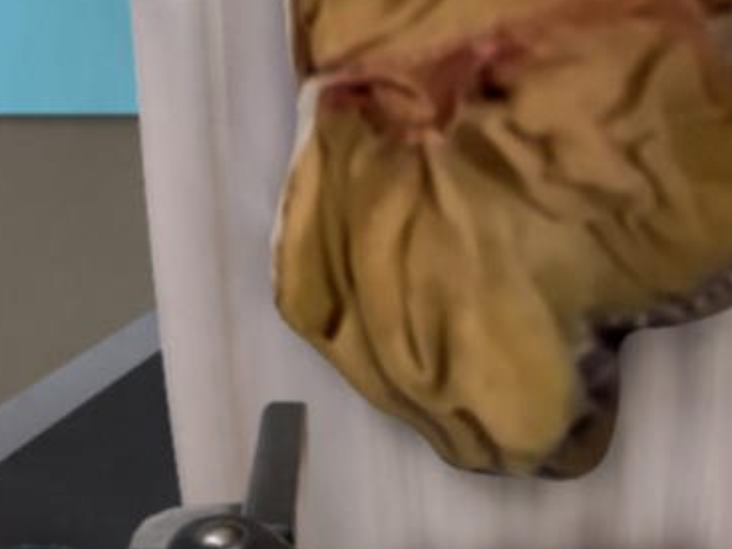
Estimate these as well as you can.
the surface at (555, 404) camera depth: 25.8 cm.
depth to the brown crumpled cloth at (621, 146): 23.9 cm.
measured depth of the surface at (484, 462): 27.6 cm.
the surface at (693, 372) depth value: 28.2 cm.
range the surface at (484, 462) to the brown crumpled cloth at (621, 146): 8.8 cm.
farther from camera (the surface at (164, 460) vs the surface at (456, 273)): The surface at (164, 460).
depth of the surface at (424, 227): 24.7 cm.
